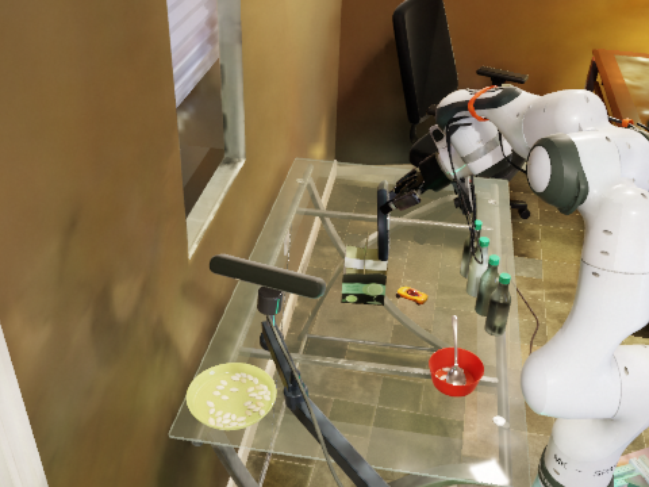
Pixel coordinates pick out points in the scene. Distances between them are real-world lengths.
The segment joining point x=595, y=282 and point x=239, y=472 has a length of 91 cm.
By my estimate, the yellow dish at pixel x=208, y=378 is 159 cm from the camera.
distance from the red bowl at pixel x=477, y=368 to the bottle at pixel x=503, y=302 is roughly 18 cm
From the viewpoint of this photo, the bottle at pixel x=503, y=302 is 167 cm away.
